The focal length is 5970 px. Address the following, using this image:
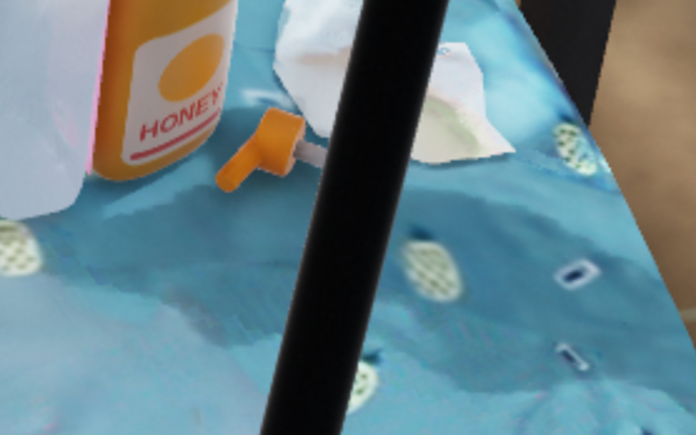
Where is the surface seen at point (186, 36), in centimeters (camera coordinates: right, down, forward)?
(-8.0, -9.0, 295.3)

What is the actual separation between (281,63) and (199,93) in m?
0.099

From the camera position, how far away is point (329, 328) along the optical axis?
2452 millimetres

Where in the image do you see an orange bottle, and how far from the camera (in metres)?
(151, 71), 2.955 metres

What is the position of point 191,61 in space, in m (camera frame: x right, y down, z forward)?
(-0.078, -0.078, 2.970)

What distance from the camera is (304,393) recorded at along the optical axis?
8.114 ft

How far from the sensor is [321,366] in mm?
2464

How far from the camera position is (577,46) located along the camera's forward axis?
3.666 m

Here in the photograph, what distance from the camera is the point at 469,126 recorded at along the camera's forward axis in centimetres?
306.8

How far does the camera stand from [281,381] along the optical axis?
2.478 meters

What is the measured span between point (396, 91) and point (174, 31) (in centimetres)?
57.3

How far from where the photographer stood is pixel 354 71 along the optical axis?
7.831ft

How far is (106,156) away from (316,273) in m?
0.565

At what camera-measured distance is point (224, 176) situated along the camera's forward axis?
2994 millimetres
